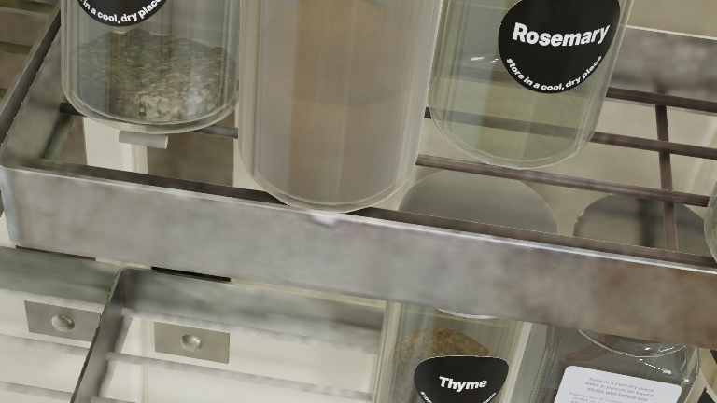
The spot at pixel 694,246 and the spot at pixel 36,352 differ in depth, and the closer of them is the spot at pixel 694,246.
Measured from the camera, the closer of the spot at pixel 61,239 and the spot at pixel 248,302 is the spot at pixel 61,239.
The z-distance from the camera to the spot at pixel 653,195 is 299 millimeters.
As the crow flies, the spot at pixel 366,256 to the spot at pixel 248,302 is 150 millimeters.
Measured point to point, the spot at pixel 36,352 and the spot at pixel 694,246 are 252 millimeters apart.
